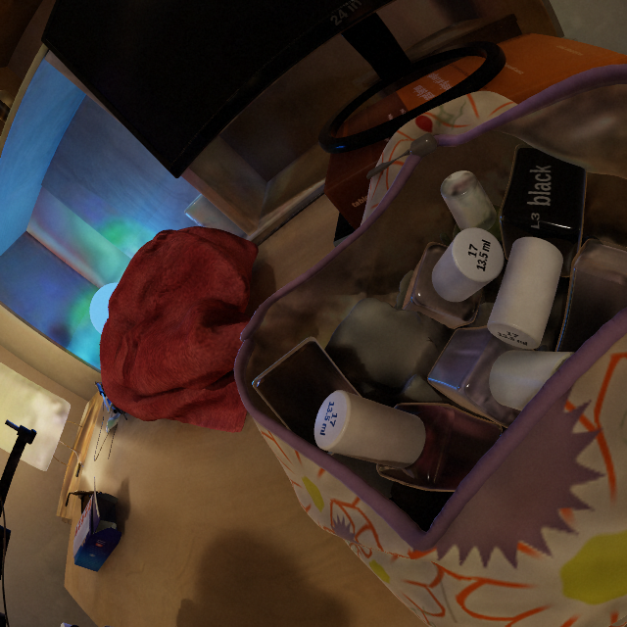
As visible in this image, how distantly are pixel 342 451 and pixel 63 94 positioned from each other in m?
0.69

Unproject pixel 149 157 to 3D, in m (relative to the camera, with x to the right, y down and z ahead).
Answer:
(-0.352, -0.335, 0.532)

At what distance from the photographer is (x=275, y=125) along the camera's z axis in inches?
20.48

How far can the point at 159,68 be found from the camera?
0.22m

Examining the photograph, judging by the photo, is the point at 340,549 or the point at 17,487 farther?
the point at 17,487

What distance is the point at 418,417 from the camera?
3.31 inches

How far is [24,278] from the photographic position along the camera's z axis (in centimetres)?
55.6

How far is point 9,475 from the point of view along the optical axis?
308 millimetres

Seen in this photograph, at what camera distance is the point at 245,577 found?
0.14 meters

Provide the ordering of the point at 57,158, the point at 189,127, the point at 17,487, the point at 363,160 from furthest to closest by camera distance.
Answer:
the point at 17,487 > the point at 57,158 > the point at 189,127 > the point at 363,160

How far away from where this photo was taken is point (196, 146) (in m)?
0.29

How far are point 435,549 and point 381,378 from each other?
0.07 metres

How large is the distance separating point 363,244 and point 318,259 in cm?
16.1

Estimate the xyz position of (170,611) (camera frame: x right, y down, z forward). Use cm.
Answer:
(-12.2, 25.5, 15.1)

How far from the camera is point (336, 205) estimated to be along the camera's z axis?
202 mm

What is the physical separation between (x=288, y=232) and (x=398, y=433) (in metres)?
0.35

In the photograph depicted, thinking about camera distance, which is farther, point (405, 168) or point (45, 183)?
point (45, 183)
